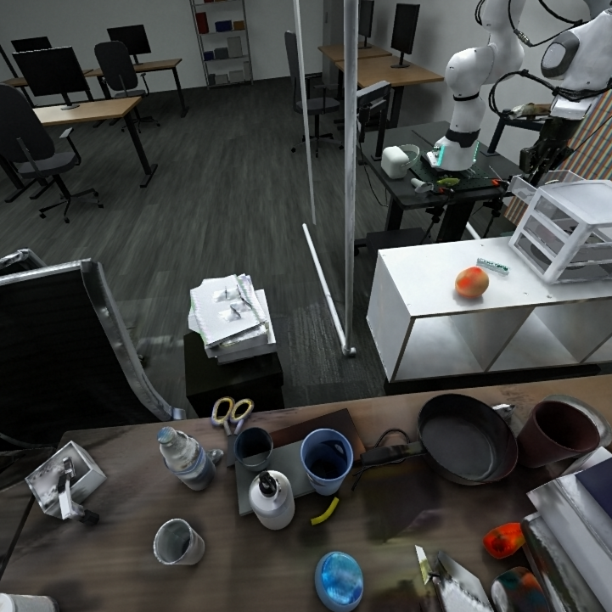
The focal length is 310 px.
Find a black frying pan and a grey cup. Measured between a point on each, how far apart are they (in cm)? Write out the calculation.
Black frying pan: pixel (449, 444), depth ≈ 62.7 cm
Grey cup: pixel (177, 544), depth ≈ 53.3 cm
Difference in the image plane ≈ 53.8 cm
Depth difference = 62.7 - 53.3 = 9.4 cm
Distance = √(difference in the image plane² + depth difference²) = √(53.8² + 9.4²) = 54.6 cm
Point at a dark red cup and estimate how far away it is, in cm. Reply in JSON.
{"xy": [574, 434], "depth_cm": 53.4}
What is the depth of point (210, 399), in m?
1.09
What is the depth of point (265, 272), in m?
2.32
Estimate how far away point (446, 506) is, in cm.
56.0
